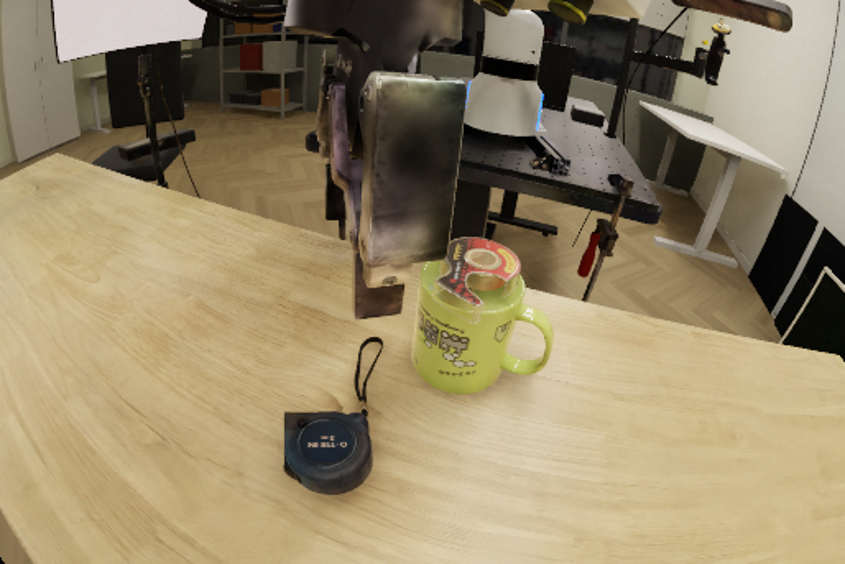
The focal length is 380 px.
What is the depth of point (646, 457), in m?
0.250
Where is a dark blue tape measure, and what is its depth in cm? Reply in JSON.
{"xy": [318, 446], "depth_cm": 21.3}
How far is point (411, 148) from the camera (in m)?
0.102
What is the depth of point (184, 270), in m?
0.394
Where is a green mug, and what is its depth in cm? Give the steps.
Location: (449, 365)
Edges: (414, 324), (553, 339)
Apparent size = √((553 - 414)² + (339 - 324)²) = 140 px
Physical size ≈ 11.3 cm
Distance from the camera = focal length · physical size / apparent size = 380 · 11.3 / 140 = 30.7 cm
